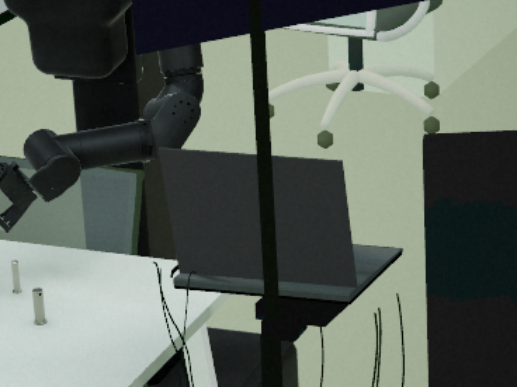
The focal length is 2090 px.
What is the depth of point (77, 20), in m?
4.113
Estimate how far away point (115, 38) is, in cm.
417.6
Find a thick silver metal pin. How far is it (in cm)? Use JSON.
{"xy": [40, 314], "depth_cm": 376.4}
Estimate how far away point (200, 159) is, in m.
3.359
